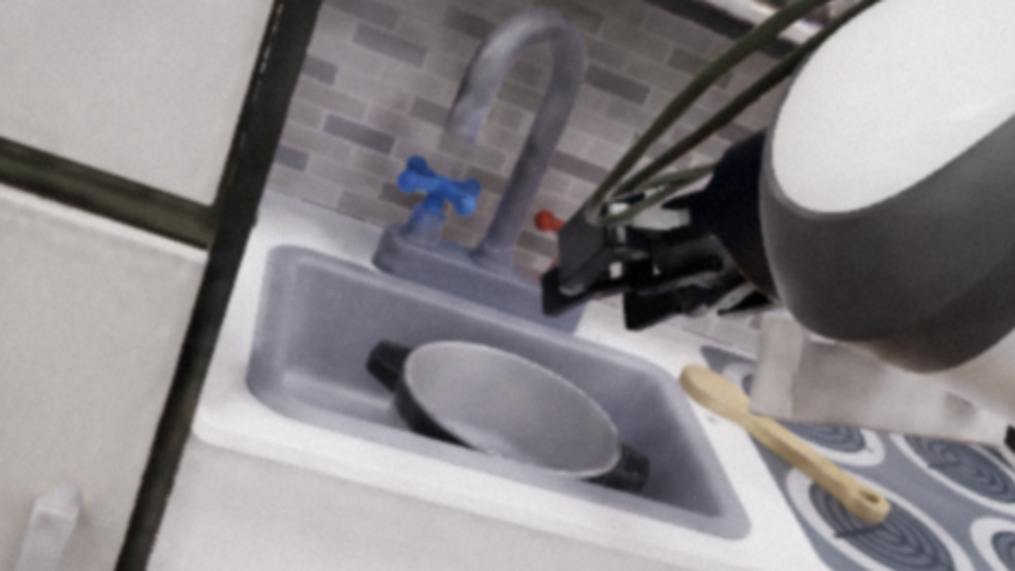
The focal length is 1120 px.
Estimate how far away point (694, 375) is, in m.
0.686
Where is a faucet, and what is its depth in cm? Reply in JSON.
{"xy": [543, 149], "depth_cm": 63.1}
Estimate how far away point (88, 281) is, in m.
0.413
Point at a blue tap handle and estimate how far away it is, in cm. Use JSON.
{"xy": [418, 173], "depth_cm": 64.8}
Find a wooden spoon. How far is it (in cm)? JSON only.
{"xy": [854, 497], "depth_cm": 62.8}
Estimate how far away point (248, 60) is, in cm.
38.6
